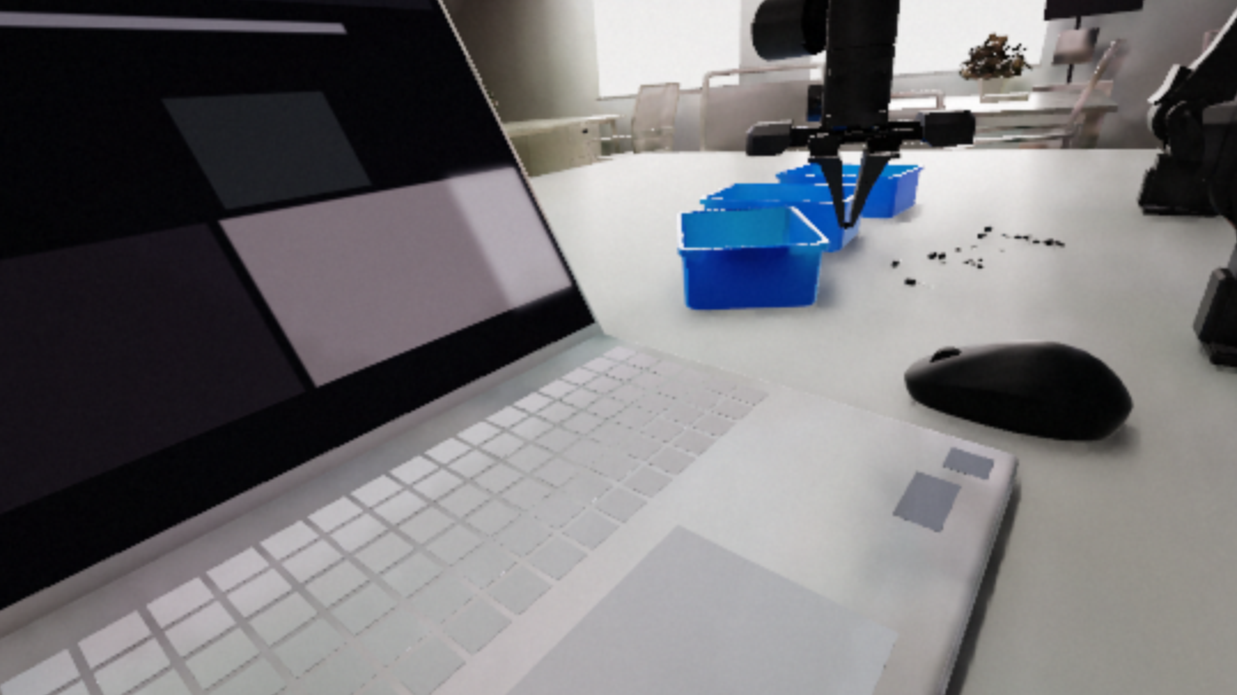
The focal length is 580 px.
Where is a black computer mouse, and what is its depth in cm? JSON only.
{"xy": [1027, 404], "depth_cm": 29.0}
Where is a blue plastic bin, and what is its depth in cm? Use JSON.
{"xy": [751, 274], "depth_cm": 48.2}
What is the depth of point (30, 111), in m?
0.220
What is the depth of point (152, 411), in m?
0.227
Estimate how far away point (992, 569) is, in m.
0.222
